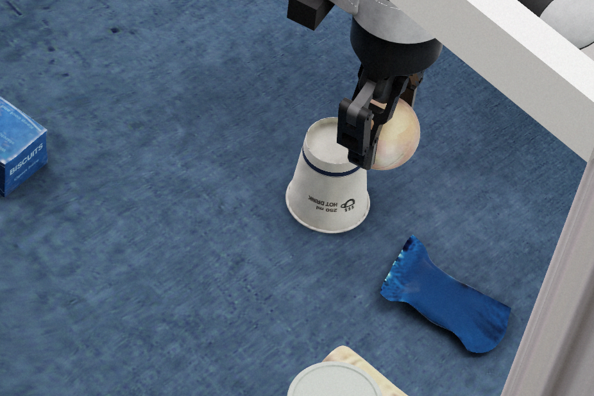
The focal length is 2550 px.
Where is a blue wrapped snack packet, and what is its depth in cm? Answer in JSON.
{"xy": [405, 282], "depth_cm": 220.1}
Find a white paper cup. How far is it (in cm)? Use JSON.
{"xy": [330, 175], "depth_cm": 220.3}
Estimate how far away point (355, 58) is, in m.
2.38
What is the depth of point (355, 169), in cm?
220.7
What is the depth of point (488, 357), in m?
2.19
